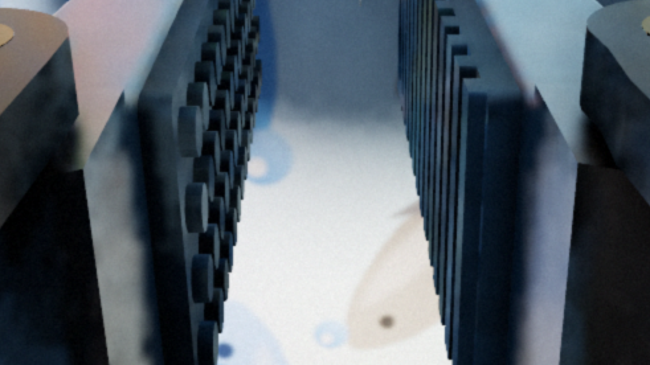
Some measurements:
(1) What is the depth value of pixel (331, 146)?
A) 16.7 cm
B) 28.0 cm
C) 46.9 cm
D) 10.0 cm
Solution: A) 16.7 cm
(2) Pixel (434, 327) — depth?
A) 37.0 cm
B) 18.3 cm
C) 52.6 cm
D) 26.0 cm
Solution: B) 18.3 cm
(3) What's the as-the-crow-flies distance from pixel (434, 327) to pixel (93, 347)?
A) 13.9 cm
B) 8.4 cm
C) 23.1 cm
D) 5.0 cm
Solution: A) 13.9 cm
